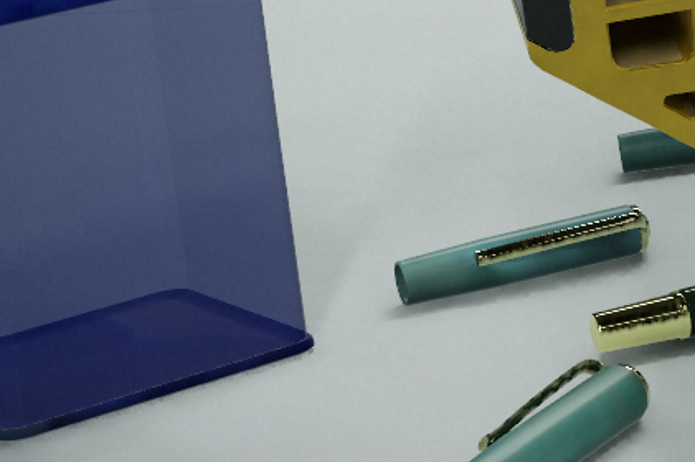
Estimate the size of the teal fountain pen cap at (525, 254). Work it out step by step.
Actual size ≈ 6.3 cm
Edges: (396, 285), (648, 225)
Size in the image = √((648 - 396)² + (285 - 225)²) = 259 px
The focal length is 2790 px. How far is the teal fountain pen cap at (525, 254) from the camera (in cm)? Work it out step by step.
Depth = focal length × actual size / size in the image = 2790 × 6.3 / 259 = 67.9 cm
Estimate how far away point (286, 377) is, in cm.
62.8
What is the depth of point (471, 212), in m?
0.757
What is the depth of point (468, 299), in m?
0.670
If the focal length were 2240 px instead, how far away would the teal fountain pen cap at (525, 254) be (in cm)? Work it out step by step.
Depth = focal length × actual size / size in the image = 2240 × 6.3 / 259 = 54.5 cm
